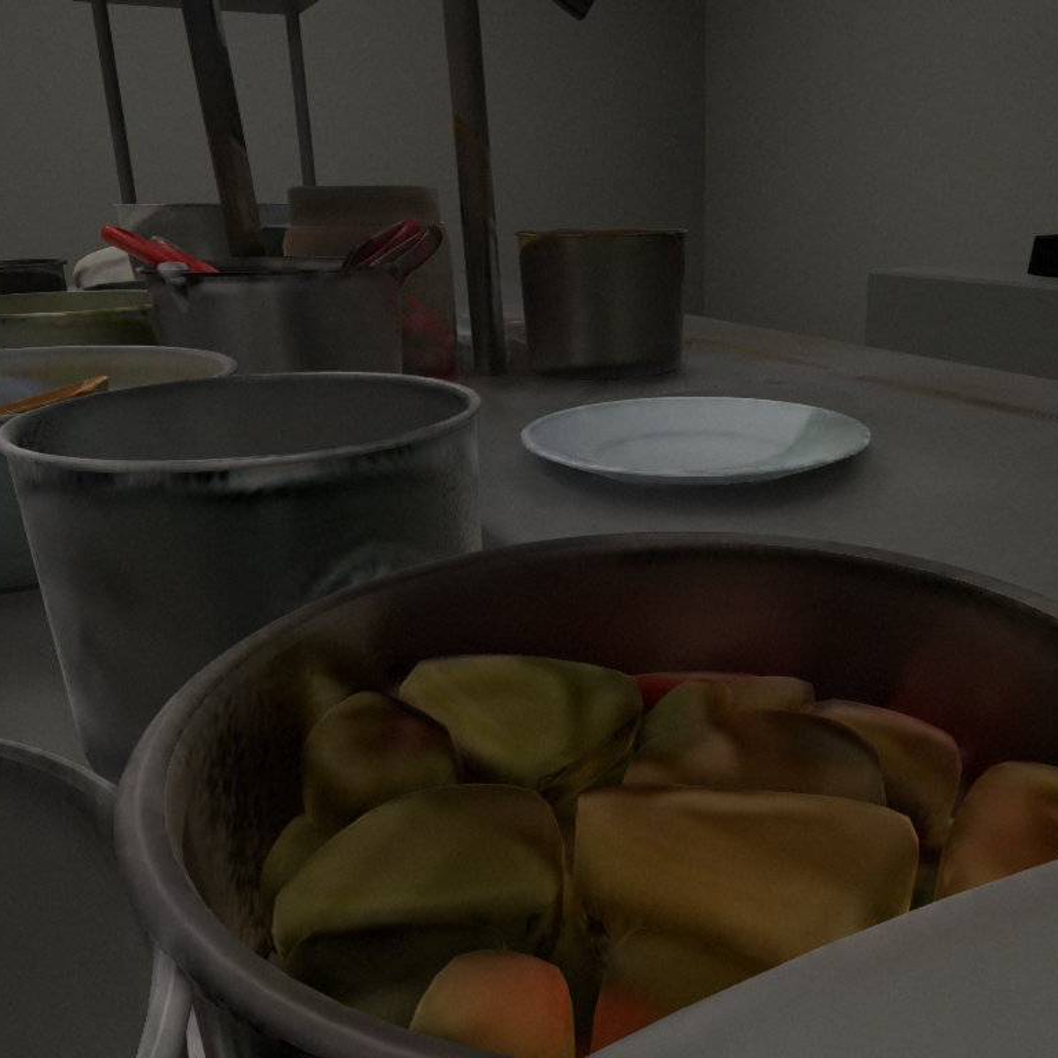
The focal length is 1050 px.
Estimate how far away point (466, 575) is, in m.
0.17
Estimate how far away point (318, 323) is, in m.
0.60
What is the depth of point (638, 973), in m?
0.10
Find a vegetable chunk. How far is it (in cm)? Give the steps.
Position in the image: (806, 858)
Endpoints: (574, 874), (915, 874)
Span in the image = 915 - 574 = 341 px
Real span ≈ 3.7 cm
Depth = focal length * real span / span in the image = 1050 * 3.7 / 341 = 11.4 cm
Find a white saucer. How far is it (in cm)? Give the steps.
Position in the image: (729, 447)
Endpoints: (522, 442), (868, 442)
Span in the image = 868 - 522 = 346 px
Real span ≈ 18.5 cm
Depth = focal length * real span / span in the image = 1050 * 18.5 / 346 = 56.1 cm
